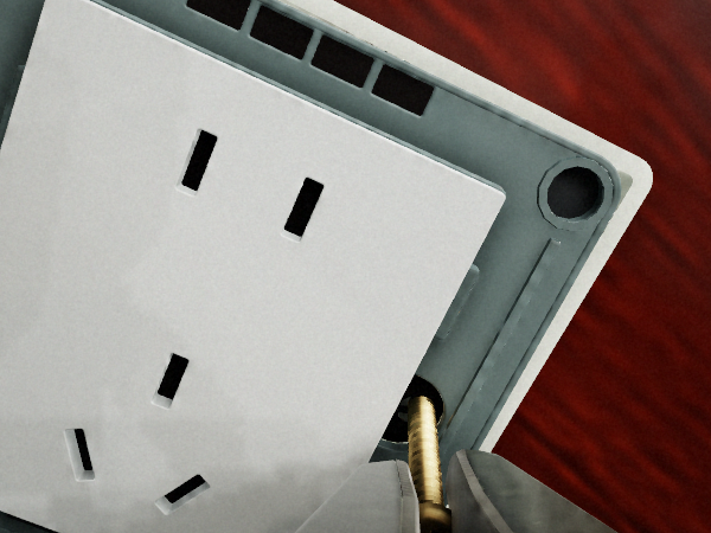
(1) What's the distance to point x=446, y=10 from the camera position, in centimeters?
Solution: About 11.4 cm.
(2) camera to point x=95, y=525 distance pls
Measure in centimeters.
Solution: About 9.4 cm.
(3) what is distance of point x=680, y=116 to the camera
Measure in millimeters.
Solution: About 118 mm.
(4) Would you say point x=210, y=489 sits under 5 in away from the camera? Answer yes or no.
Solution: Yes.
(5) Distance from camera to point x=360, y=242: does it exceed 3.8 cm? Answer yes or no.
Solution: Yes.
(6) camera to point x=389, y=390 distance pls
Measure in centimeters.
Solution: About 8.7 cm.
